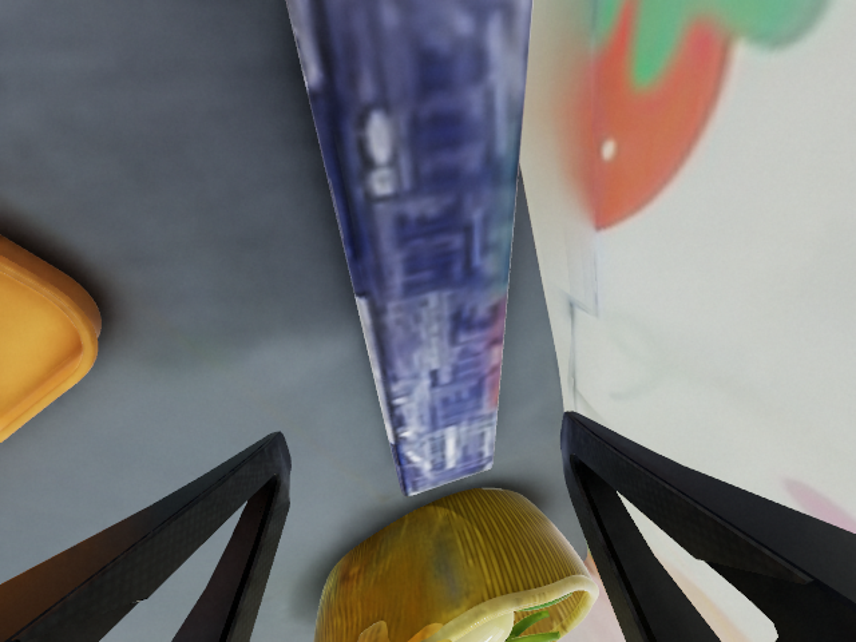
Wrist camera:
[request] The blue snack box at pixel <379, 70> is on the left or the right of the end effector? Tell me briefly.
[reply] Easy: left.
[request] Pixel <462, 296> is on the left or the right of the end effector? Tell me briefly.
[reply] Easy: right.
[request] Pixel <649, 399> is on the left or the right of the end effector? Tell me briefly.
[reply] Easy: right.
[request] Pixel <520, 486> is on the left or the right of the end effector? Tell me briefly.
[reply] Easy: right.
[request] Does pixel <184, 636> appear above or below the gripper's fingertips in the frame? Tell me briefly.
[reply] Pixel <184, 636> appears below the gripper's fingertips in the frame.
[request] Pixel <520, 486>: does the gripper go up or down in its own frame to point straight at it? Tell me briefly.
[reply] The gripper should go down.
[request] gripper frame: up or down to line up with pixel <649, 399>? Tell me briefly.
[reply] Shift down.
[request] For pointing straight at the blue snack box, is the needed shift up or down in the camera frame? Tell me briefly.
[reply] Direction: up.
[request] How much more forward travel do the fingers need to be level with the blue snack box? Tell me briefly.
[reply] About 4 centimeters along the axis.
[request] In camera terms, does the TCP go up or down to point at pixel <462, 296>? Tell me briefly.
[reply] Camera frame says up.
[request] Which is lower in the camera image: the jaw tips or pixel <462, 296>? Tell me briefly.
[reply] In the camera image, the jaw tips appear lower than pixel <462, 296>.
